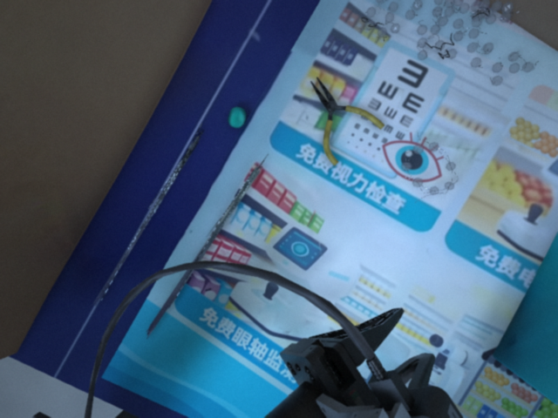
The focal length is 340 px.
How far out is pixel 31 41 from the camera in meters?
0.307

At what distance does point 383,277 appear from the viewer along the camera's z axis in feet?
1.503

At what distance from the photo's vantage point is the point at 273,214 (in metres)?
0.483

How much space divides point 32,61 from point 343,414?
38.8 cm

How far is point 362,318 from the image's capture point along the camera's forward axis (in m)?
0.459

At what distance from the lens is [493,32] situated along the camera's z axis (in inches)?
17.92

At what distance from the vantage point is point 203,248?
0.489 meters

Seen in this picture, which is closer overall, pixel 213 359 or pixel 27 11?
pixel 27 11

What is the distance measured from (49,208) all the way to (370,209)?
16.38 inches

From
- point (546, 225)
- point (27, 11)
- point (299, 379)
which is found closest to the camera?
point (299, 379)

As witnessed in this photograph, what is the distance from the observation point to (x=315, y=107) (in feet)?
1.583

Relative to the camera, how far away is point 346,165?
47.2 centimetres

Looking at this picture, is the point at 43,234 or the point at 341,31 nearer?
the point at 43,234

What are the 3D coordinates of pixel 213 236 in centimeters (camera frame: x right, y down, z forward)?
(-9.4, 3.9, 48.8)

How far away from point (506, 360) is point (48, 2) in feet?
1.993

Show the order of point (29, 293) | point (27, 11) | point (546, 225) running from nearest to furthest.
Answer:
1. point (27, 11)
2. point (546, 225)
3. point (29, 293)

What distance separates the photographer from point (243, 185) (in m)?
0.486

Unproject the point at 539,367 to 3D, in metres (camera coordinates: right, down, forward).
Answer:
(0.271, 0.165, 0.355)

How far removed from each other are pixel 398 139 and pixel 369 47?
0.137 m

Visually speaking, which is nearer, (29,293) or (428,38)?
(428,38)

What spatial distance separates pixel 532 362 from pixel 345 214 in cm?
26.1

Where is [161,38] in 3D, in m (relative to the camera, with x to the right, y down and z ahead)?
(-0.156, -0.227, 0.453)
